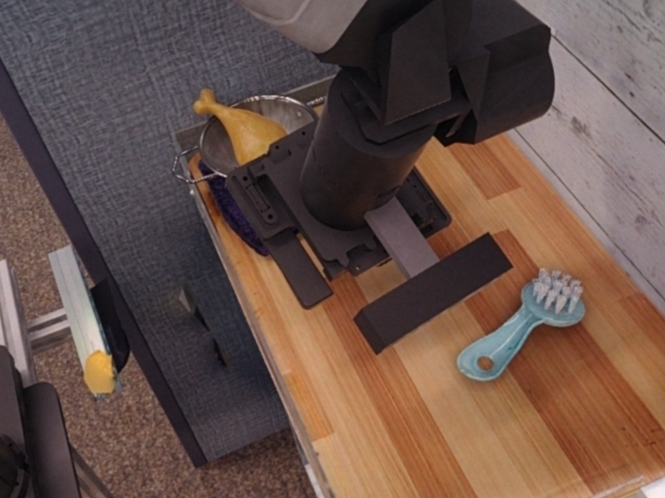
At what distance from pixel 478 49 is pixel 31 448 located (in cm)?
36.3

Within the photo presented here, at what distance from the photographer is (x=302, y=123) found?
0.637 metres

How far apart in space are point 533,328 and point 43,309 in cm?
92.4

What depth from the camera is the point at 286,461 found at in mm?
1048

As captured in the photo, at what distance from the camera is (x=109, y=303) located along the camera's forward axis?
60.4 cm

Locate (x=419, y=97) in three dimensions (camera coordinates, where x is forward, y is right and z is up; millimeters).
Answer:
(365, 39, 68)

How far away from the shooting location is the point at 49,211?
1.376 meters

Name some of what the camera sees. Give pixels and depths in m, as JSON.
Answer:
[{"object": "scrub brush", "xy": [568, 305], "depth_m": 0.528}]

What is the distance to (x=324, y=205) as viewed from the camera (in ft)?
1.519

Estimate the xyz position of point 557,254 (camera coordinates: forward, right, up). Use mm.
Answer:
(570, 156, -4)

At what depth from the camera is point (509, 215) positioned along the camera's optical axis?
1.953 feet

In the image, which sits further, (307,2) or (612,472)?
(612,472)

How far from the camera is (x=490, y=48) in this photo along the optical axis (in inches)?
15.71

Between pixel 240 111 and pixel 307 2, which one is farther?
pixel 240 111

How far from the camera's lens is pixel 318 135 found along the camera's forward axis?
0.423 m

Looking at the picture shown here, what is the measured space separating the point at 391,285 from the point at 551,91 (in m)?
0.189

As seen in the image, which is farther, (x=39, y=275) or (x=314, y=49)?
(x=39, y=275)

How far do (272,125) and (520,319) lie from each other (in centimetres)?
23.6
